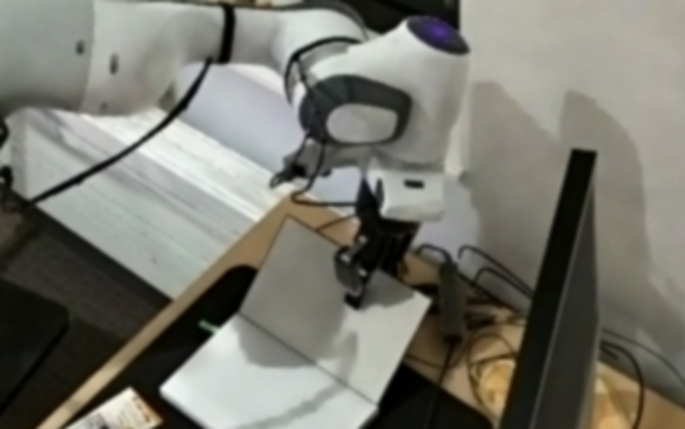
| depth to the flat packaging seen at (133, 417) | 4.5 ft |
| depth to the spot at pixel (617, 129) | 4.4 ft |
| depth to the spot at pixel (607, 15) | 4.1 ft |
